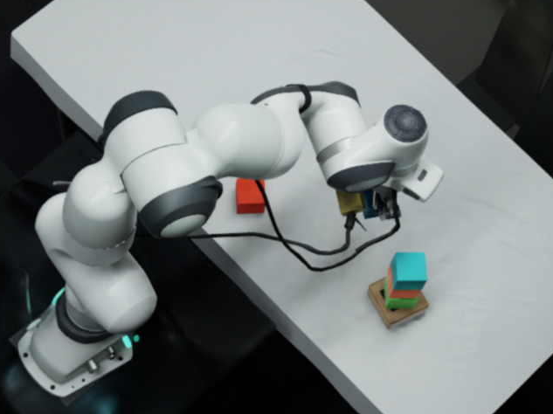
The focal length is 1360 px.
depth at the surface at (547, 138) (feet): 11.0
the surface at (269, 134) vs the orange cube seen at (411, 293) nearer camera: surface at (269, 134)
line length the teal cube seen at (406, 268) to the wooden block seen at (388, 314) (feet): 0.5
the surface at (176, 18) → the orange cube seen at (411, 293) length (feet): 2.6
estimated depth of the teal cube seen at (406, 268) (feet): 8.0
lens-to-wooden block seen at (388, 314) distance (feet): 8.4
